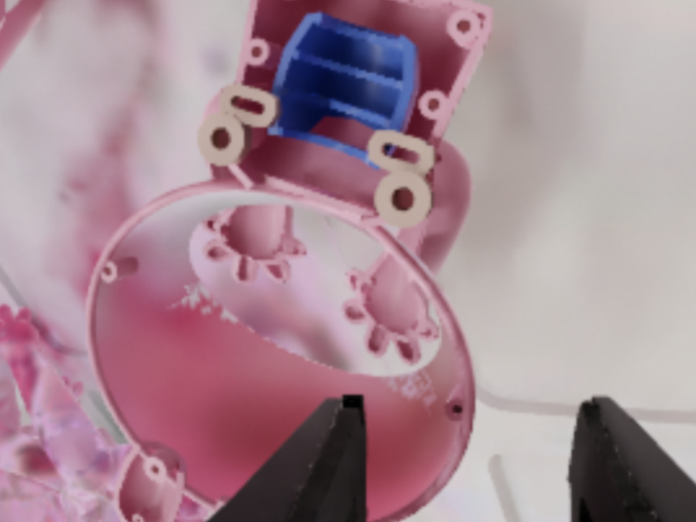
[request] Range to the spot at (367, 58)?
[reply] 10.2 cm
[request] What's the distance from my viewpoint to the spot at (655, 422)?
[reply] 14.7 cm
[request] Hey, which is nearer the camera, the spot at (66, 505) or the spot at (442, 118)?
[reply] the spot at (442, 118)
